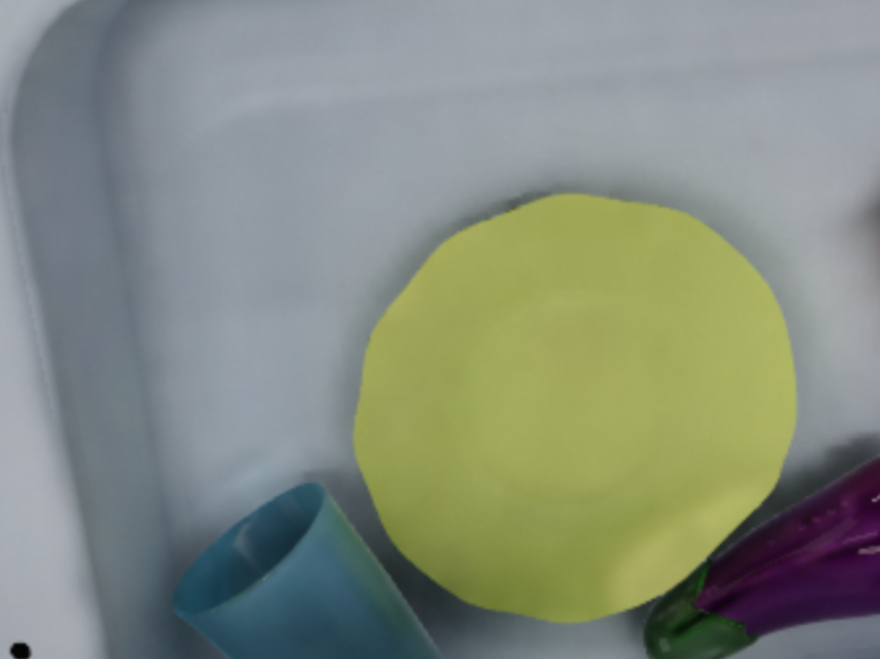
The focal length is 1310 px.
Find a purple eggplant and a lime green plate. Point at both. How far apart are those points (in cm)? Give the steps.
Purple eggplant: at (781, 571), depth ≈ 25.0 cm
Lime green plate: at (605, 342), depth ≈ 25.4 cm
Gap across the image ≈ 5.5 cm
Depth gap = 25.4 − 25.0 = 0.4 cm
Total distance = √(gap across the image² + depth gap²) = √(5.5² + 0.4²) = 5.5 cm
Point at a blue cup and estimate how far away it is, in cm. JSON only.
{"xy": [350, 655], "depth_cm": 24.6}
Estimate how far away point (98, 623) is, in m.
0.226
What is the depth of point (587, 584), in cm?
26.7
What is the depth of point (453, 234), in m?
0.251
